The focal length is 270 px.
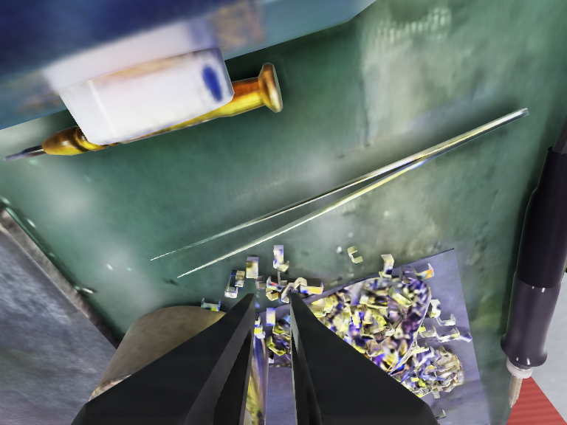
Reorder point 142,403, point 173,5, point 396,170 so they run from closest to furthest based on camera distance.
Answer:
point 173,5
point 142,403
point 396,170

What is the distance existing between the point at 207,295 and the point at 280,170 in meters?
0.10

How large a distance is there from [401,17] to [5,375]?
0.33 metres

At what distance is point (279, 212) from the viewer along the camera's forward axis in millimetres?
125

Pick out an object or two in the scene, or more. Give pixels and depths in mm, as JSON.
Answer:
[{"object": "black soldering iron", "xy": [540, 271], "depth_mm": 136}, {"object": "silver tweezers", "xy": [505, 119], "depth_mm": 106}]

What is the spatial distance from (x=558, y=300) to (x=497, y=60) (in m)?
1.92

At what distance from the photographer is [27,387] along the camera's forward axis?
8.35 inches

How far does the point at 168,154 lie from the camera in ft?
0.40

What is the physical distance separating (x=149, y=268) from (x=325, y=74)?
5.43 inches

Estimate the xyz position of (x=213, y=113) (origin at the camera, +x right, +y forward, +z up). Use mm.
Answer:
(-26, 101, 37)

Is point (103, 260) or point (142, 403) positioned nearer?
point (142, 403)

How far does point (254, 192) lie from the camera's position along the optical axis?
0.432ft

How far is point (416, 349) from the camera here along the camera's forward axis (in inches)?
7.15

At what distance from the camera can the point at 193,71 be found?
0.155 ft

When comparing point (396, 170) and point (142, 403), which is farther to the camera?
point (396, 170)

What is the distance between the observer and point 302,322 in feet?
0.27

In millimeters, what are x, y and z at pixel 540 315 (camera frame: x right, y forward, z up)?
(142, 149, -57)

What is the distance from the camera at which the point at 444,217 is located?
5.46 inches
